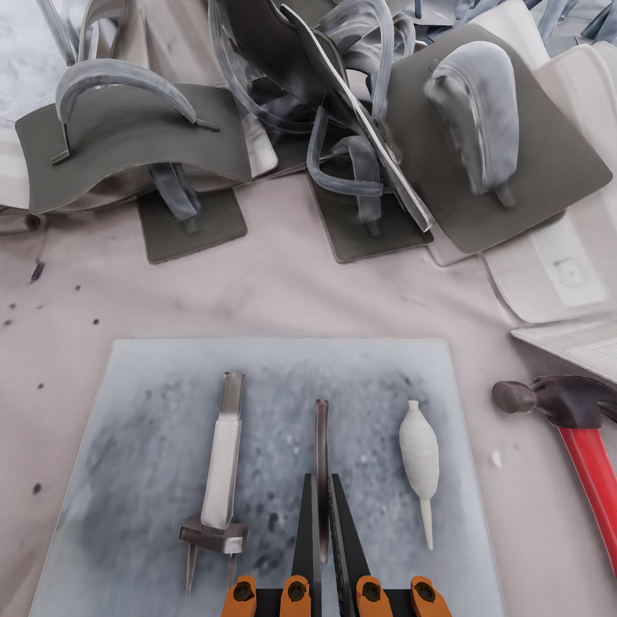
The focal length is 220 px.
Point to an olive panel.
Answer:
(157,123)

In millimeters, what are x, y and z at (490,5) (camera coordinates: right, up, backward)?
(325, 542, -394)

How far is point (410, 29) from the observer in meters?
0.277

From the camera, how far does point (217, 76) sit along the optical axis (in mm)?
278

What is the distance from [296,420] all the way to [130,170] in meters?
0.366

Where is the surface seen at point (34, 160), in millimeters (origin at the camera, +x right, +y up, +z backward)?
(-287, 155, -230)

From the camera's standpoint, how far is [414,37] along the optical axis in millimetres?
287

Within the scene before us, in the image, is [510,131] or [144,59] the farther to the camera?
[144,59]

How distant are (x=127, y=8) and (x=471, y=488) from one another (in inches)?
23.59

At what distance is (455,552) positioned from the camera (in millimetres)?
149

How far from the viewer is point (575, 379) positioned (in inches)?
7.36

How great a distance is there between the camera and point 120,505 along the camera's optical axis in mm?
157

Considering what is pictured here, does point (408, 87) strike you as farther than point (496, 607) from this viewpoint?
Yes

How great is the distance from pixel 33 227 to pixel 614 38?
0.946m

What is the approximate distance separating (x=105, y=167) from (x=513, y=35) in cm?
47.4

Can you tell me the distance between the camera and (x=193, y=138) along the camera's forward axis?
9.24 inches

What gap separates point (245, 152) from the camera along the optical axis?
0.882ft

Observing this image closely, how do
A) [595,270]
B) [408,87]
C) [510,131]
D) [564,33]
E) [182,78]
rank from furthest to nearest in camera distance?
[564,33] → [182,78] → [408,87] → [595,270] → [510,131]
